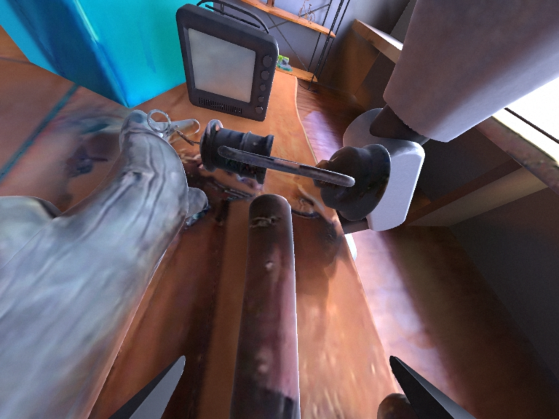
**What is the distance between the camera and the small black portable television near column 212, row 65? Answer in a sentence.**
It's roughly 330 millimetres from the lens.

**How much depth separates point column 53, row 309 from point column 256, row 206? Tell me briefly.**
136 millimetres more distance.

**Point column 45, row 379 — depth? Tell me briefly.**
Around 90 millimetres.

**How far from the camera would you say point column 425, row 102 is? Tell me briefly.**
Roughly 281 millimetres.

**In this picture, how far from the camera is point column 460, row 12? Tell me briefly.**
211 millimetres or so.

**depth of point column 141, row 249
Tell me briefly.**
About 142 millimetres from the camera.

